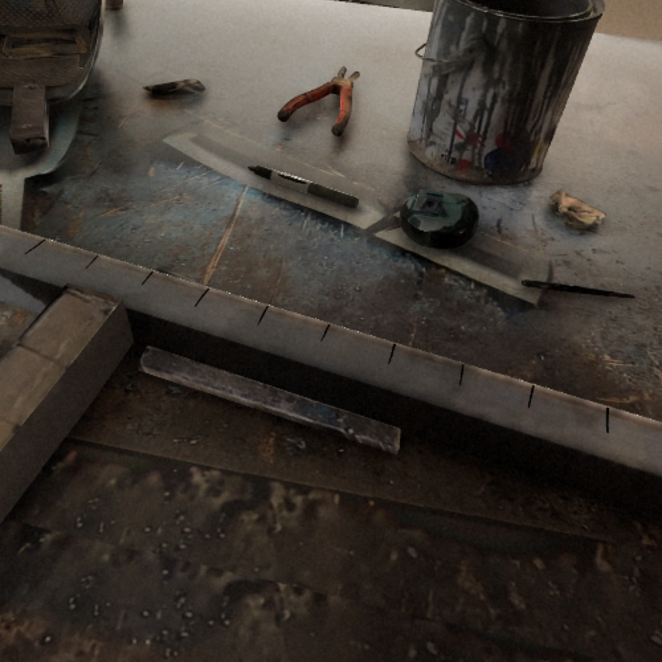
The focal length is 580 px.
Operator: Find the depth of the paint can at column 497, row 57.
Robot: 23.3 in.
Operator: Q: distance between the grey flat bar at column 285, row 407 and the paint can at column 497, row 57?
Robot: 16.7 in.
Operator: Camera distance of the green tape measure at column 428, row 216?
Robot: 23.2 in.
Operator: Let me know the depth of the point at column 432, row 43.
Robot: 25.4 in.
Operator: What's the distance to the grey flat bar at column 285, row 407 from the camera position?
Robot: 17.7 in.
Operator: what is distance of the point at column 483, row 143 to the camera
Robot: 26.0 in.
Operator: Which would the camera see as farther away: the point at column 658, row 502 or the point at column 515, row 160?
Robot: The point at column 515, row 160.
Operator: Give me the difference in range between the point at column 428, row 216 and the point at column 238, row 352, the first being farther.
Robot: 5.7 in.
